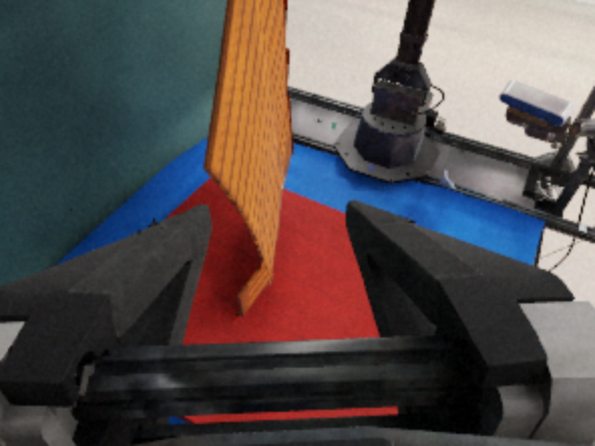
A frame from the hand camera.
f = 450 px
How far left/right must the TCP travel to sit in line with the polo shirt at (250, 115)?
Left by 2.0 cm
Is the point at (252, 195) less than 40 cm from where the fingers end? Yes or no?
Yes
Moving forward 14 cm along where it's aimed, does the hand stay short of the polo shirt at (250, 115)? Yes or no?
Yes
How far do the arm's fingertips sit from the point at (254, 143)?
Approximately 22.9 cm
my fingertips and the point at (220, 79), less than 7 cm apart? Yes or no?
No
